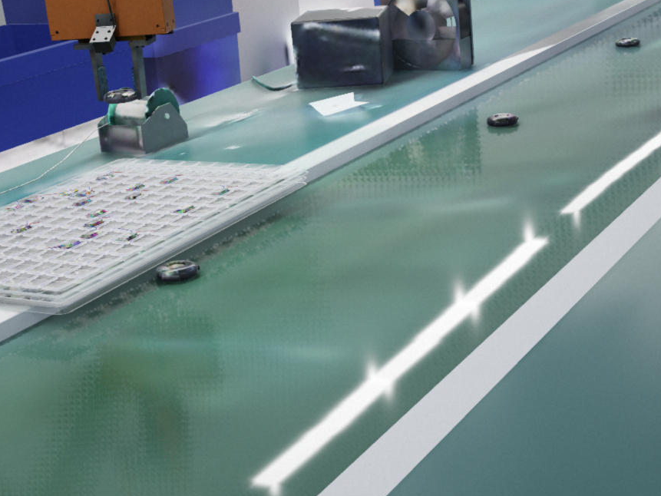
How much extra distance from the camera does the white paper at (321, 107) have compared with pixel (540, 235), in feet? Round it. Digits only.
2

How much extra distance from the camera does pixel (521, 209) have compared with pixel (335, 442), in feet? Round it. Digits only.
2

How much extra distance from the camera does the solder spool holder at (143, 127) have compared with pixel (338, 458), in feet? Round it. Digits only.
3

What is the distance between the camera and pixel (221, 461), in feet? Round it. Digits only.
3

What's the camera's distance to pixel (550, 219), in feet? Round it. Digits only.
5

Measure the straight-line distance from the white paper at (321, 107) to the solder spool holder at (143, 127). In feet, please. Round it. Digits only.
1

